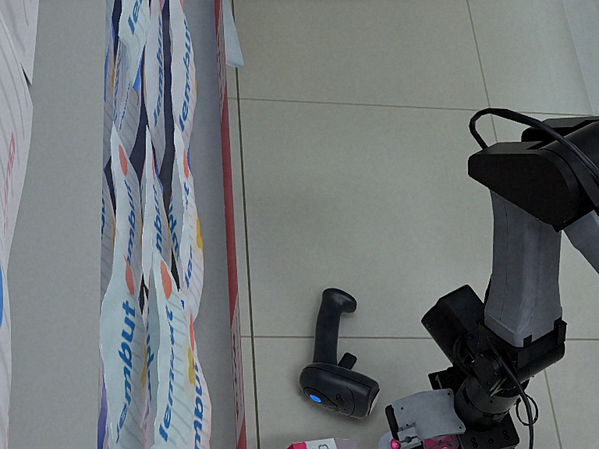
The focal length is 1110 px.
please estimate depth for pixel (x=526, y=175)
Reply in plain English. About 91.4 cm.
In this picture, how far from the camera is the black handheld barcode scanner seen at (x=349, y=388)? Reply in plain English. 137.7 cm, roughly.
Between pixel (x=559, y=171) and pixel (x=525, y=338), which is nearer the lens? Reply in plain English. It looks like pixel (x=559, y=171) is nearer.
